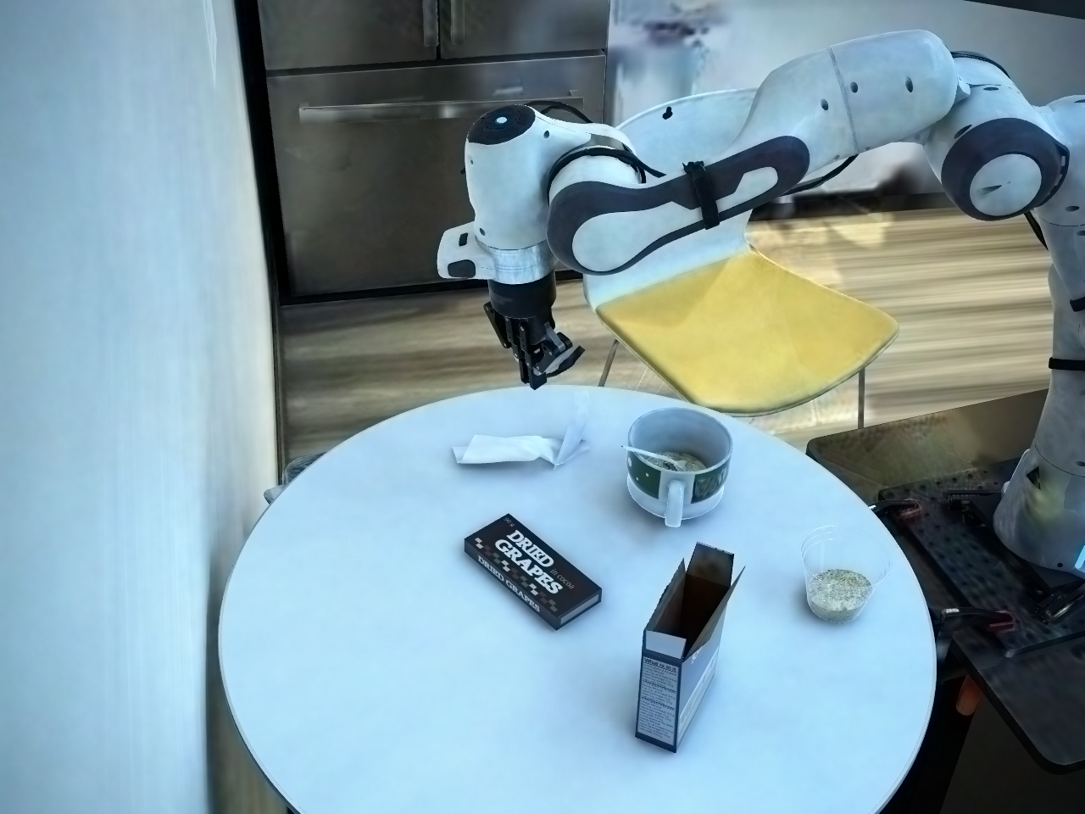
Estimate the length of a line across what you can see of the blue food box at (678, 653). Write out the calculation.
Real size ≈ 19.8 cm
Edge pixels: (652, 744), (709, 545)
Size in pixels = √((709 − 652)² + (744 − 545)²) = 207 px
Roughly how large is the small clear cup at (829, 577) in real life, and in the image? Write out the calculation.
Real size ≈ 10.0 cm
Edge pixels: (808, 605), (865, 530)
Size in pixels = √((865 − 808)² + (605 − 530)²) = 94 px
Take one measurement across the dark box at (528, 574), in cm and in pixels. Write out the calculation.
Real size ≈ 6.9 cm
Edge pixels: (512, 593), (551, 548)
Size in pixels = √((551 − 512)² + (593 − 548)²) = 60 px
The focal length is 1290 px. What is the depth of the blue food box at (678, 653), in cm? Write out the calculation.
Distance from the camera = focal length × real size / size in pixels = 1290 × 19.8 / 207 = 123.4 cm
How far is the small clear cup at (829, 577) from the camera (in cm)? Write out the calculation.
Distance from the camera = focal length × real size / size in pixels = 1290 × 10.0 / 94 = 137.2 cm
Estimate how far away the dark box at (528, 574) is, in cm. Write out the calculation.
Distance from the camera = focal length × real size / size in pixels = 1290 × 6.9 / 60 = 148.3 cm
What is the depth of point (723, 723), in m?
1.26
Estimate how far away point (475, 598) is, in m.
1.39
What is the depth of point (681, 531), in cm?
147.9
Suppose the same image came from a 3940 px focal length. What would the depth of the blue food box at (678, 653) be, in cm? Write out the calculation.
Distance from the camera = focal length × real size / size in pixels = 3940 × 19.8 / 207 = 376.9 cm
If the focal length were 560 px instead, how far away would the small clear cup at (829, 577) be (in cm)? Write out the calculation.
Distance from the camera = focal length × real size / size in pixels = 560 × 10.0 / 94 = 59.6 cm
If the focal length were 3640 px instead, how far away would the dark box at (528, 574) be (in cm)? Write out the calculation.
Distance from the camera = focal length × real size / size in pixels = 3640 × 6.9 / 60 = 418.6 cm
